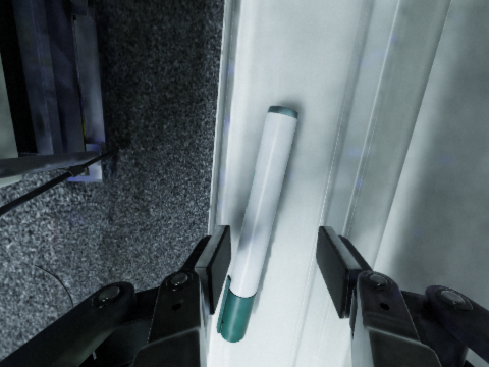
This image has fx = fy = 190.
<question>on the wrist cam picture how far up or down is the spot at (269,77) from where the fingers aim
1) up: 9 centimetres
2) down: 9 centimetres</question>
<answer>1</answer>
<question>Tell me the distance from the camera to the spot at (269,77).
1) 32 centimetres
2) 6 centimetres
3) 10 centimetres
4) 18 centimetres</question>
<answer>3</answer>
